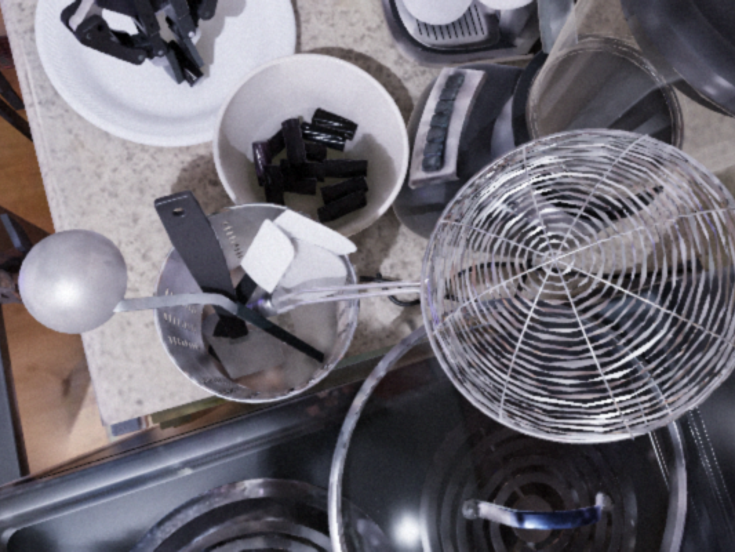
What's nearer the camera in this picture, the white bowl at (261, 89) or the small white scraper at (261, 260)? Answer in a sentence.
Comparing how far the white bowl at (261, 89) and the small white scraper at (261, 260) are from the camera, the nearer is the small white scraper.

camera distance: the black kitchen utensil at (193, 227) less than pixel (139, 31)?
Yes.

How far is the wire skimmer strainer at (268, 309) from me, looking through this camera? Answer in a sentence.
In this image, the depth of the wire skimmer strainer at (268, 309) is roughly 420 millimeters.

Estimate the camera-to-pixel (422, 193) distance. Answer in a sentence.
Relative to the camera, pixel (422, 193) sits at a depth of 495 millimeters.

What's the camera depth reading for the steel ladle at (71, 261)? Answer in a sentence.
The depth of the steel ladle at (71, 261) is 316 millimeters.

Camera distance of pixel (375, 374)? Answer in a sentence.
Pixel (375, 374) appears at a camera distance of 453 millimeters.

